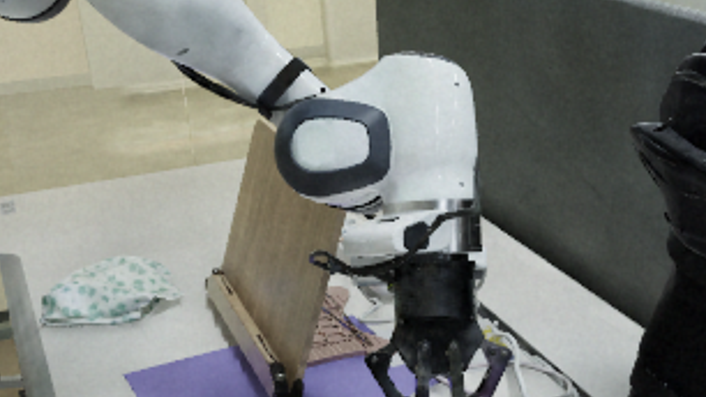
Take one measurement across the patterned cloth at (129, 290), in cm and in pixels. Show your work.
Actual size ≈ 17.9 cm
Edge pixels: (51, 290), (179, 290)
Apparent size = 179 − 51 = 128 px
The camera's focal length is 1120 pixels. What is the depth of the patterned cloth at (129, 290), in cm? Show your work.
Distance from the camera = focal length × actual size / apparent size = 1120 × 17.9 / 128 = 156.6 cm
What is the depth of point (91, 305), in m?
1.561
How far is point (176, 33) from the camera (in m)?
1.021
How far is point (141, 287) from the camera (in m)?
1.623
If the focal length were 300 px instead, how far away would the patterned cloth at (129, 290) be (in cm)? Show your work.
Distance from the camera = focal length × actual size / apparent size = 300 × 17.9 / 128 = 42.0 cm
